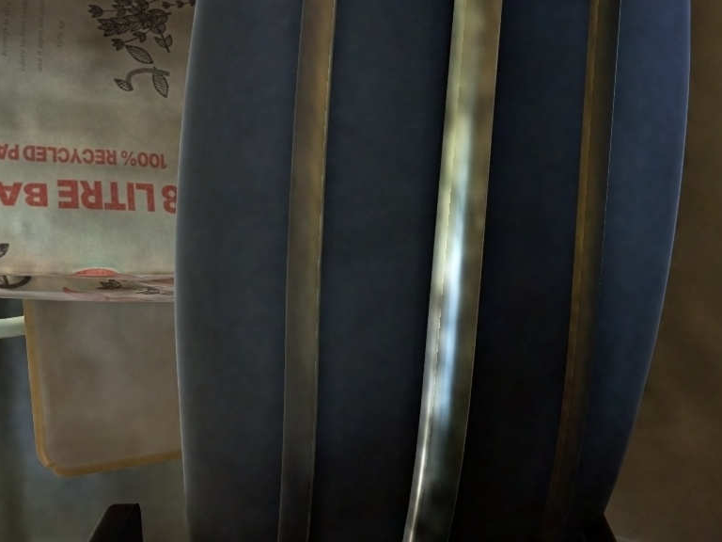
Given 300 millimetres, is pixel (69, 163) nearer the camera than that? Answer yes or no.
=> no
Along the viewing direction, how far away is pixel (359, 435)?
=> 135 millimetres.
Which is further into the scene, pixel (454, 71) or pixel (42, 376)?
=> Pixel (42, 376), it's more distant.
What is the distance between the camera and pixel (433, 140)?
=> Approximately 132 millimetres.
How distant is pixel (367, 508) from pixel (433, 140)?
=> Roughly 62 millimetres in a straight line.
